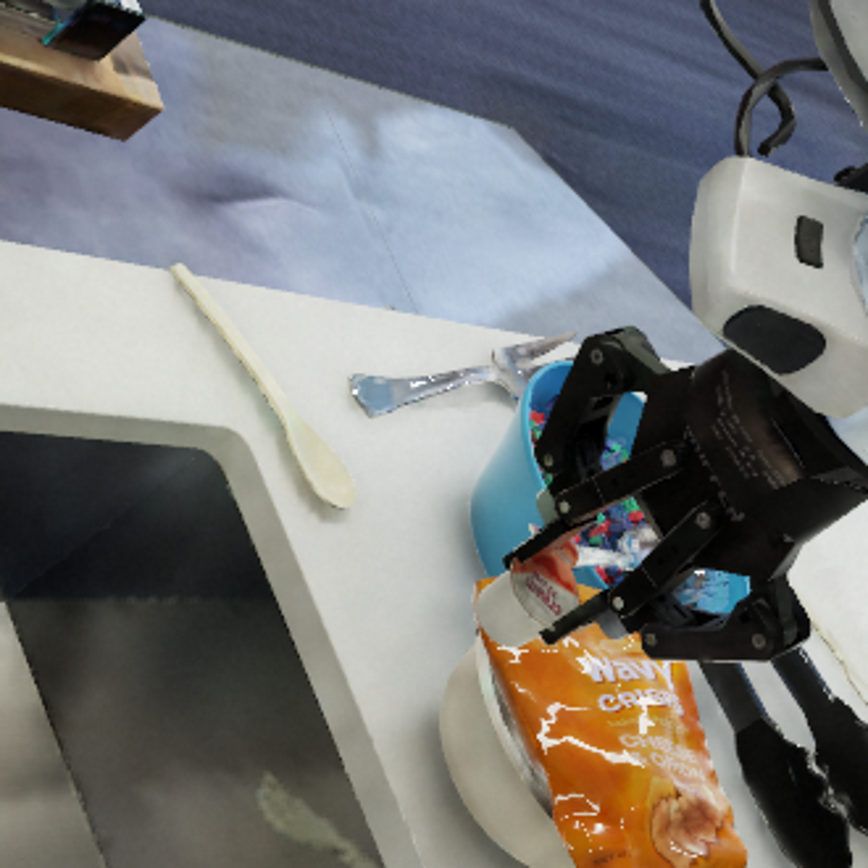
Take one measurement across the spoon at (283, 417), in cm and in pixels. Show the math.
Actual size ~ 14.0 cm
Edges: (171, 267), (349, 505)
Size in the image = sqrt((349 - 171)**2 + (505 - 267)**2) = 297 px
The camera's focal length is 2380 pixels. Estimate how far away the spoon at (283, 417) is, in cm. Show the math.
Distance = focal length * actual size / size in the image = 2380 * 14.0 / 297 = 112.2 cm
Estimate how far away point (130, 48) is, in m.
1.27
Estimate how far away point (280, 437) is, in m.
1.12
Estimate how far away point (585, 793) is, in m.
1.02
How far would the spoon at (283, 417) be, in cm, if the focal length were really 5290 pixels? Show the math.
Distance = focal length * actual size / size in the image = 5290 * 14.0 / 297 = 249.4 cm
